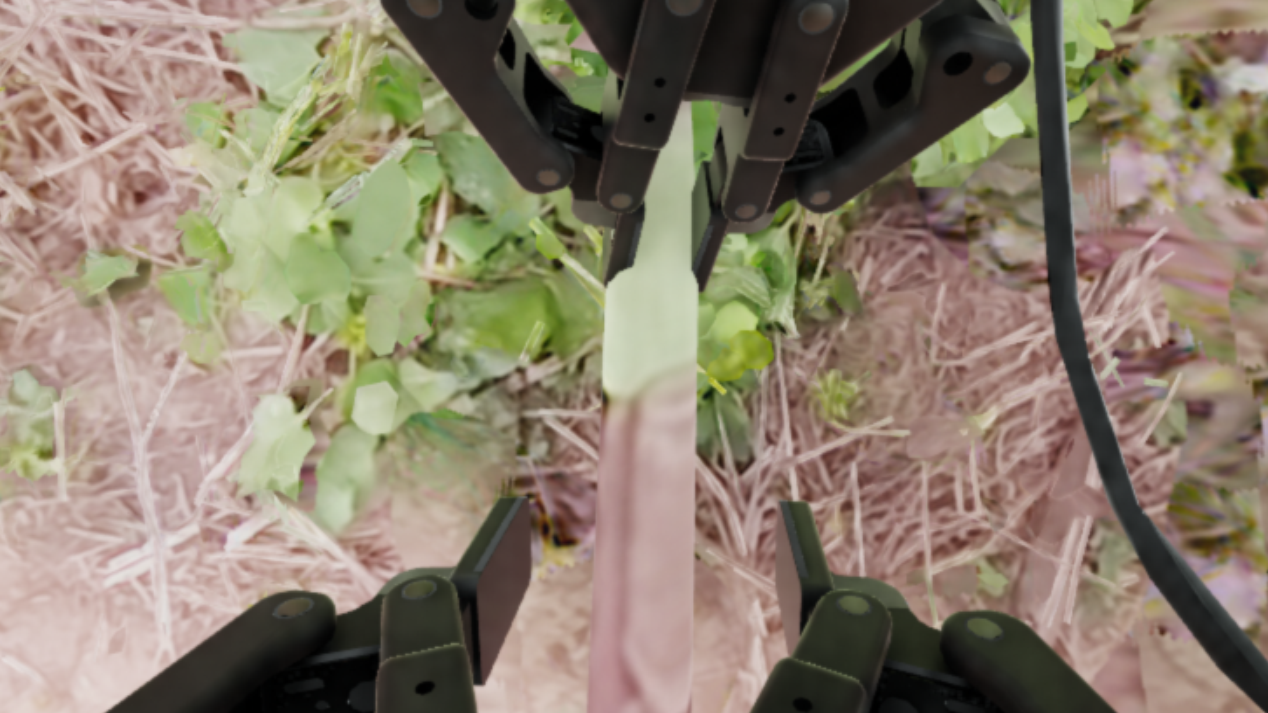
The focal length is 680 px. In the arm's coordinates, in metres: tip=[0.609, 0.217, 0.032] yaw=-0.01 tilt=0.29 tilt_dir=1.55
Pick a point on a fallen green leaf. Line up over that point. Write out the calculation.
Fallen green leaf: at (280, 460)
Spot straight below the gripper: (659, 511)
Gap right in the picture ~ -0.290 m
Gap up in the picture ~ -0.022 m (measured parallel to the ground, though from here the point appears above the landing spot)
Picture right, in the arm's axes = (cos(yaw), sin(yaw)) = (cos(-0.01), sin(-0.01)) = (1.000, -0.010)
Picture up, in the arm's axes = (-sin(yaw), cos(yaw)) = (0.010, 1.000)
Move = gap right * picture right + gap up * picture up = -0.290 * (1.000, -0.010) + (-0.022) * (0.010, 1.000) = (-0.290, -0.019) m
Target = tip + move = (0.609, 0.217) + (-0.290, -0.019) = (0.319, 0.198) m
Distance to move = sqrt((-0.290)**2 + (-0.019)**2) = 0.291 m
Already lined up (within 0.02 m)? 0.291 >= 0.02, so no
